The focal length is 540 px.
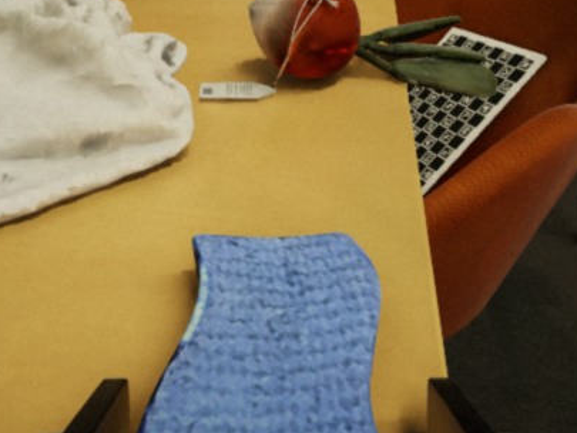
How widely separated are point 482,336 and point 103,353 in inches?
45.56

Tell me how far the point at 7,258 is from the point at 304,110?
0.21 m

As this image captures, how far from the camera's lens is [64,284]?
0.21 metres

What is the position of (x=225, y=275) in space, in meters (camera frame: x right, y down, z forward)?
(-0.022, 0.020, 0.189)

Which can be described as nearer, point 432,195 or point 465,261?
point 432,195

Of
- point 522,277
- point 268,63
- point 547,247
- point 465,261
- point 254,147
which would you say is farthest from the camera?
point 547,247

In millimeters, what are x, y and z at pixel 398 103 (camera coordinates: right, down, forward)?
(76, -79, 376)

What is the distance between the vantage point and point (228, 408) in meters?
0.15

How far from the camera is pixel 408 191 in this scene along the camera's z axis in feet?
0.91

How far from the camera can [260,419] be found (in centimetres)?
14.3

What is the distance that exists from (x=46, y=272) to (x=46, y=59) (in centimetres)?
12.1

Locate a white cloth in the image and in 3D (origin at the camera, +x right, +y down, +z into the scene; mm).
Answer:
(13, 144), at (-134, -35, 262)

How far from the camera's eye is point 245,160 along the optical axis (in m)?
0.30

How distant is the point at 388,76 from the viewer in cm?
42.2

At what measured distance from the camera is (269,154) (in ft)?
1.02

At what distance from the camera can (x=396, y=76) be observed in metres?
0.41

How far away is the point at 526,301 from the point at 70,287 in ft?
4.22

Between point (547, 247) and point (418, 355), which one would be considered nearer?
point (418, 355)
